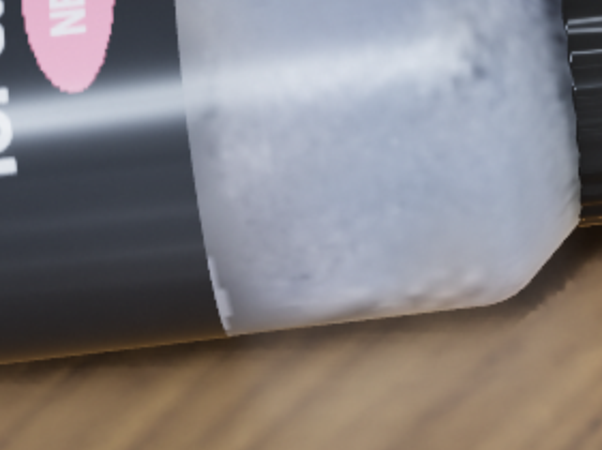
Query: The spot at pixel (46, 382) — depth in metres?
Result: Approx. 0.36 m.
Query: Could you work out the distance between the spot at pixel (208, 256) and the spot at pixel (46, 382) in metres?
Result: Approx. 0.05 m.
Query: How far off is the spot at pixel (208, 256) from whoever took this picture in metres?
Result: Approx. 0.32 m.
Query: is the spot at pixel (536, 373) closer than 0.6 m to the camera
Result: Yes.
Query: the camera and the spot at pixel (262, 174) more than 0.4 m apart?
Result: No.
